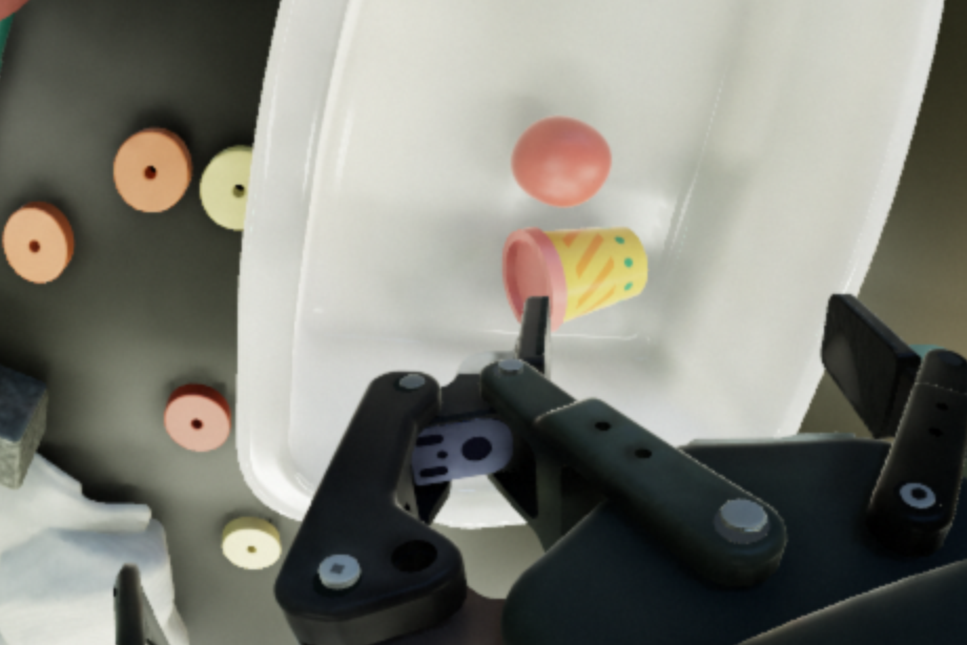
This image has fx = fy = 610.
Q: left/right distance from the fingertips to pixel 301,423
[centimetres] Just the number. Count right as positive.
A: -13.6
Q: To get my fingers lined up with the orange disc near 167,150, which way and how far do I move sideways? [centimetres] Just the number. Count right as positive.
A: -20.0
Q: Find how much pixel 848,423 is above or below the end effector axis, per the wrist camera. [centimetres] Just the number. Count up as positive.
A: -24.6
Q: Please state the horizontal and vertical adjustment that aligns the gripper's axis with pixel 377,137. [centimetres] Just the number. Positive means right and up.
A: (-12.0, 3.9)
Q: How far ahead of the fingertips, along the gripper's axis, is pixel 377,137? [centimetres] Just the number.
A: 10.1
Q: Along the gripper's forward direction, how far do the fingertips have left to the orange disc near 167,150? [centimetres] Just the number.
A: 5.3
Q: left or right to line up w/ pixel 848,423?
A: right
